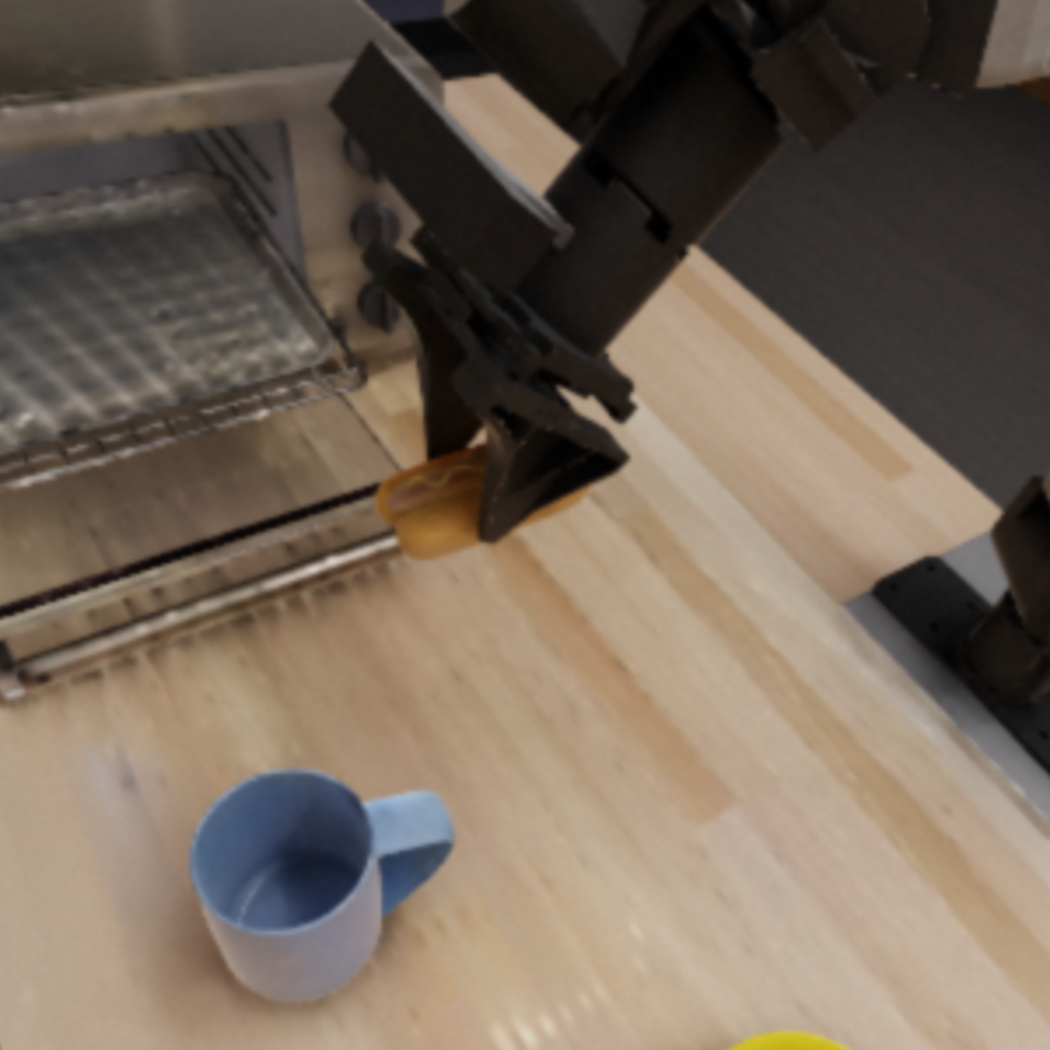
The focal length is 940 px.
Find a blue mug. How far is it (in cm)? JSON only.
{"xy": [274, 855], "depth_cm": 49.5}
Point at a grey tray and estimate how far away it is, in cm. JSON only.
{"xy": [40, 278], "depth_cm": 59.1}
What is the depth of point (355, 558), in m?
0.62
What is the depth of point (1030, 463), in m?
2.08
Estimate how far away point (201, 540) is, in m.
0.58
